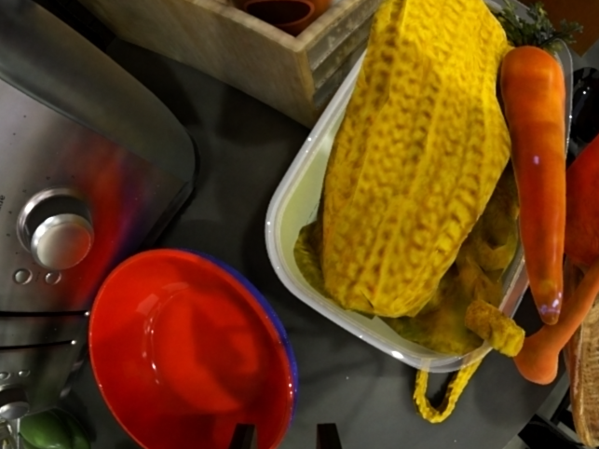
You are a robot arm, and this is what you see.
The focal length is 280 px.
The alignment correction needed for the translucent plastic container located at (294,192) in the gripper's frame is 0.3 centimetres right and 10.4 centimetres up.
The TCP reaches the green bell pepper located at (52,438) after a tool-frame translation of 23.5 centimetres left, 10.7 centimetres down and 6.1 centimetres forward.
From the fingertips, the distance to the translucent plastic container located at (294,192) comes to 10.7 centimetres.
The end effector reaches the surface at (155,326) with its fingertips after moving 10.1 centimetres left, 2.3 centimetres up and 8.9 centimetres forward.
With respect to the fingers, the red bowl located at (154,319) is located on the left.
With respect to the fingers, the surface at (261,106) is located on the left.
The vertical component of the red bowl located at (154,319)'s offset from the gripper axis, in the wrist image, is 2.9 centimetres up.
